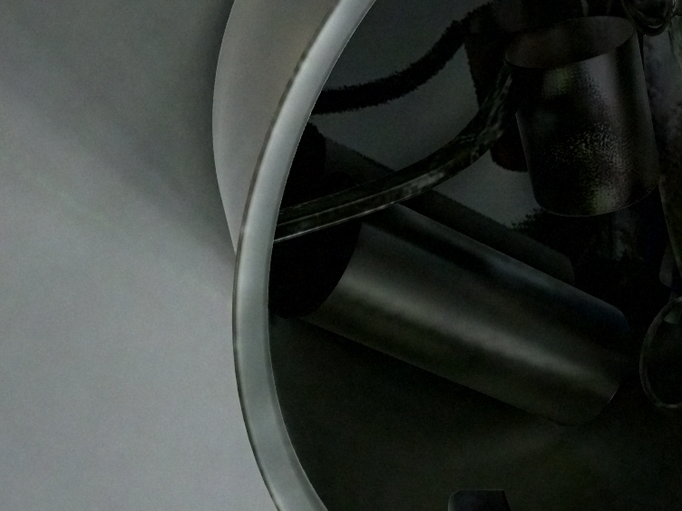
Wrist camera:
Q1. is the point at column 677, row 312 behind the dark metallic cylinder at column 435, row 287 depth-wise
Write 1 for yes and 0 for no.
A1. 1

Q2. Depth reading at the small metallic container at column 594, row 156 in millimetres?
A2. 281

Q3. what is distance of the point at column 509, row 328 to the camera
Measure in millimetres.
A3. 289

